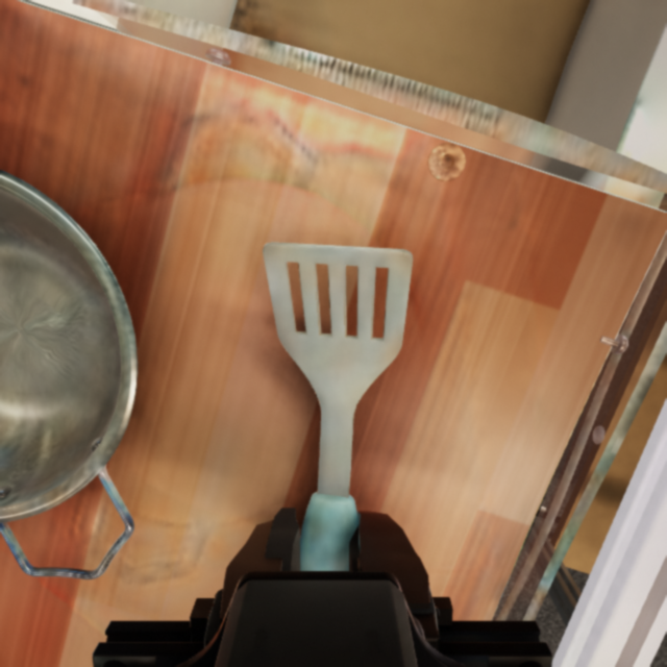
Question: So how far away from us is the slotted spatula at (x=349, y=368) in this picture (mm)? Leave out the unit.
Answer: 144

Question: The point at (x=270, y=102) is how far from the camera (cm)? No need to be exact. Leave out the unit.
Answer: 15

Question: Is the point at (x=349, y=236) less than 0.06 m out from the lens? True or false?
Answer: false

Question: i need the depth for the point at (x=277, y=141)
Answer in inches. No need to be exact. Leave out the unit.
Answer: 6

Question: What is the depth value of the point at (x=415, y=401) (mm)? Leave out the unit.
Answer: 164

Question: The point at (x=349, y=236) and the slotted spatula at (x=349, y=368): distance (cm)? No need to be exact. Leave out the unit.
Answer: 4

